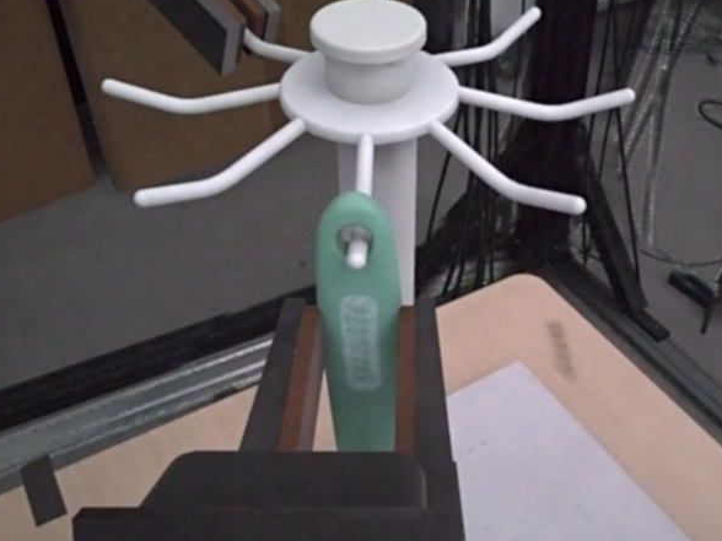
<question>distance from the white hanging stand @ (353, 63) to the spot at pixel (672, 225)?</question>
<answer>1.73 m</answer>
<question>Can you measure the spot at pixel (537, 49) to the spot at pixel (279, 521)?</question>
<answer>1.48 m</answer>
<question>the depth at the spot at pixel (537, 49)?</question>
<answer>1.45 m</answer>
